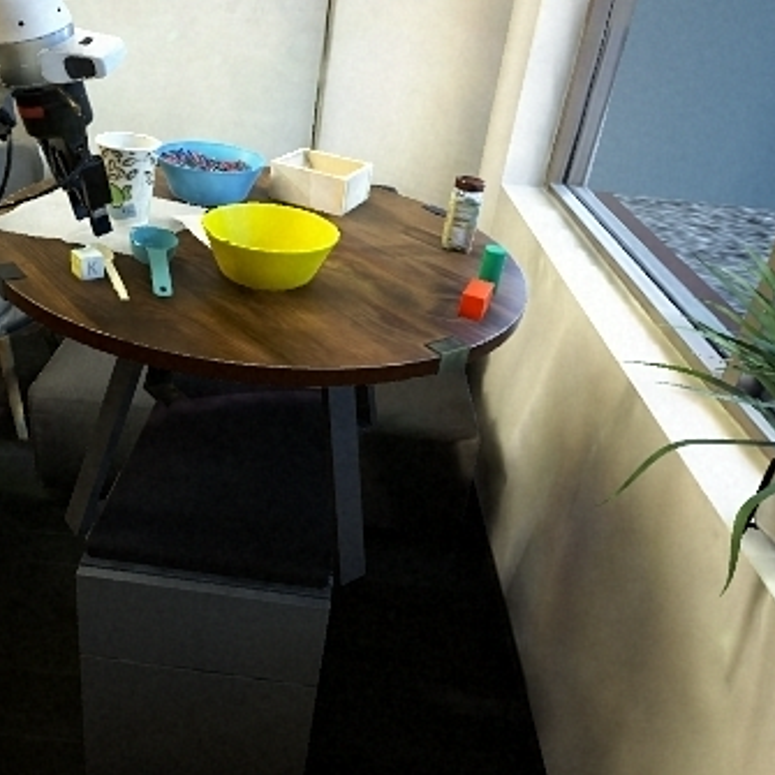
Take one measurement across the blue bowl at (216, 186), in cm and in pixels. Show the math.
True span ≈ 14.5 cm
Opposite edges: (164, 173), (258, 173)
Span in pixels = 258 − 164 = 94 px
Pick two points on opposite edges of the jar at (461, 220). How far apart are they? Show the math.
True span ≈ 9.1 cm
Opposite edges: (454, 251), (468, 192)
Span in pixels = √((468 − 454)² + (251 − 192)²) = 61 px
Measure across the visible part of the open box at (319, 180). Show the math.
True span ≈ 17.2 cm
Opposite edges: (270, 169), (367, 192)
Span in pixels = √((367 − 270)² + (192 − 169)²) = 100 px
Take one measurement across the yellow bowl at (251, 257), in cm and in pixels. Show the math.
True span ≈ 14.4 cm
Opposite edges: (212, 247), (330, 247)
Span in pixels = 330 − 212 = 118 px
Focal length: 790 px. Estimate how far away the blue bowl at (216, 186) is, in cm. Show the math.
Distance = focal length × true span ÷ span in pixels = 790 × 14.5 ÷ 94 = 121.9 cm
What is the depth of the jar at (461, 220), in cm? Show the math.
Distance = focal length × true span ÷ span in pixels = 790 × 9.1 ÷ 61 = 117.9 cm
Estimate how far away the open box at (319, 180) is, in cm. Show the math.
Distance = focal length × true span ÷ span in pixels = 790 × 17.2 ÷ 100 = 135.9 cm
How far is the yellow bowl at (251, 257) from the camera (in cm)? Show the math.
Distance = focal length × true span ÷ span in pixels = 790 × 14.4 ÷ 118 = 96.4 cm
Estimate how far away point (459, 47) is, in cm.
256.7
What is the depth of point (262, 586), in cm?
115.5
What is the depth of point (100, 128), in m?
2.728
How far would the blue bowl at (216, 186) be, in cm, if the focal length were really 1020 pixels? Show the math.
Distance = focal length × true span ÷ span in pixels = 1020 × 14.5 ÷ 94 = 157.3 cm
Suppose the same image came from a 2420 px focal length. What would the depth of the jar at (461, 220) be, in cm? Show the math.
Distance = focal length × true span ÷ span in pixels = 2420 × 9.1 ÷ 61 = 361.0 cm
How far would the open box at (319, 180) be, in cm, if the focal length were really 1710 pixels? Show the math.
Distance = focal length × true span ÷ span in pixels = 1710 × 17.2 ÷ 100 = 294.1 cm
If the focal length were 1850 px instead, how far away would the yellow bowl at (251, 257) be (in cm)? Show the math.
Distance = focal length × true span ÷ span in pixels = 1850 × 14.4 ÷ 118 = 225.8 cm
